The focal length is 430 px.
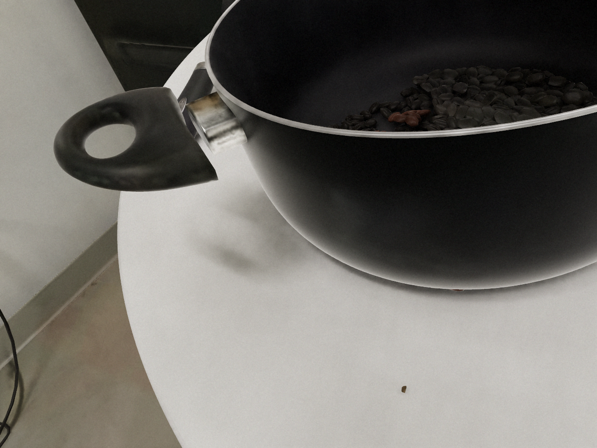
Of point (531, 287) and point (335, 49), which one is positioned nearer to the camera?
point (531, 287)

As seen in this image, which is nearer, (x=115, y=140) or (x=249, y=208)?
(x=249, y=208)

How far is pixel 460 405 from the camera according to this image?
0.569ft

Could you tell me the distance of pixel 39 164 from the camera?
3.825ft

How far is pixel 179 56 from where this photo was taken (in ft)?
3.001

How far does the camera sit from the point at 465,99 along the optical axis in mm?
292

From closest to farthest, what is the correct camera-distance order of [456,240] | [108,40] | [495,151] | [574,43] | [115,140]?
[495,151] → [456,240] → [574,43] → [108,40] → [115,140]

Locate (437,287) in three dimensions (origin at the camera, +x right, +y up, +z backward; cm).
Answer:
(6.4, -2.9, -19.6)

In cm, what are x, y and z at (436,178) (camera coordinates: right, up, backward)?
(4.5, 1.5, -13.8)

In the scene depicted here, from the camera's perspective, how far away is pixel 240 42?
0.853ft

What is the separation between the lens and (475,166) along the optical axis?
131mm

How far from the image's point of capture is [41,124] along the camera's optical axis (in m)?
1.141

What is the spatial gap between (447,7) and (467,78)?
0.192 feet

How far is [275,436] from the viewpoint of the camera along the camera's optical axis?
18.4cm

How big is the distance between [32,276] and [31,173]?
303mm

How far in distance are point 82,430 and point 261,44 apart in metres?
1.092

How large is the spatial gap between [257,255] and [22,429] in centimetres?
117.1

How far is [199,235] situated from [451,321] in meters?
0.165

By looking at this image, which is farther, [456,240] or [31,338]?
[31,338]

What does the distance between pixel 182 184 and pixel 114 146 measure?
129.2cm

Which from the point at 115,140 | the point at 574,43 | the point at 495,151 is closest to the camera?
the point at 495,151

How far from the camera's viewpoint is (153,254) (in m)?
0.282

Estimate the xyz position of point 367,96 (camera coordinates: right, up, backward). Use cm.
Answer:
(5.5, 10.1, -33.7)
